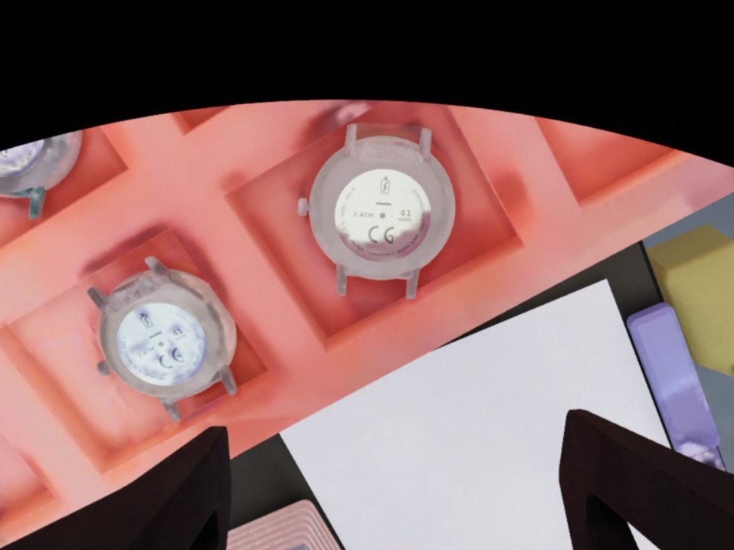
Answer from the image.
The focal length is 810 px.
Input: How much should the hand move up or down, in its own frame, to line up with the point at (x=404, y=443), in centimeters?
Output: Down: 12.6 cm
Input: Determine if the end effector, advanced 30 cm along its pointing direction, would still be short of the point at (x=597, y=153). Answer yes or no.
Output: No
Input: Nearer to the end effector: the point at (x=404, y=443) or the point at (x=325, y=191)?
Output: The point at (x=325, y=191)
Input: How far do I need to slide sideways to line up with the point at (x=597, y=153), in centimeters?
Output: Right: 6.5 cm
